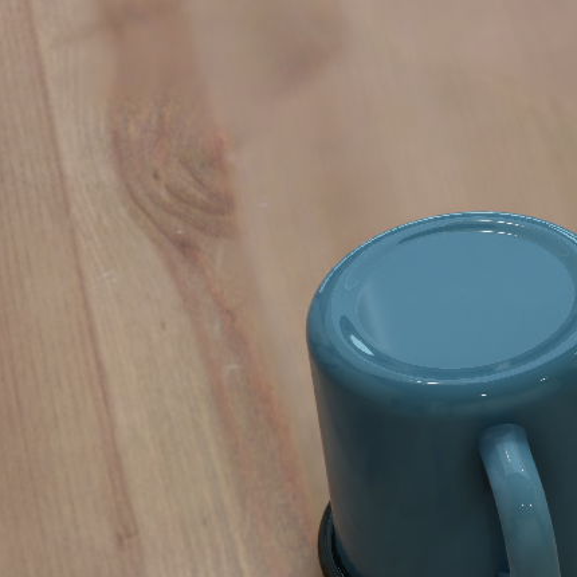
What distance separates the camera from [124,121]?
1270 mm

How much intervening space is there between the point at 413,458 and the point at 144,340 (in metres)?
0.172

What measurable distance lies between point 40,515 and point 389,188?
16.6 centimetres

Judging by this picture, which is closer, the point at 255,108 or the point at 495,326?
the point at 495,326

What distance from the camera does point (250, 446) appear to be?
1.138 meters

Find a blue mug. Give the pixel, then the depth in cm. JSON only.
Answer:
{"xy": [408, 346], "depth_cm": 103.3}

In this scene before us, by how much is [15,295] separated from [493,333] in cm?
21.6

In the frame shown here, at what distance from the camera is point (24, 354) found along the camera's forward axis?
1.183m

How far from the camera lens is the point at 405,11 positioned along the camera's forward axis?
129.9cm

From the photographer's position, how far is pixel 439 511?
1.037 m

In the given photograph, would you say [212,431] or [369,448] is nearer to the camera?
[369,448]

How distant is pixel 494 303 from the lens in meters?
1.043

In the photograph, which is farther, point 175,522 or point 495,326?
point 175,522

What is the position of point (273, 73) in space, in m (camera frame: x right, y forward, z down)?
(-0.005, 1.281, -0.066)

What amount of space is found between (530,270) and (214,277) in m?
0.171

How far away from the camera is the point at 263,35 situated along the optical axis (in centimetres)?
129.8

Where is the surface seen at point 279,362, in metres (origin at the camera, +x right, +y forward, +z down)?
(-0.002, 1.166, 0.021)

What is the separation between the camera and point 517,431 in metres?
1.018
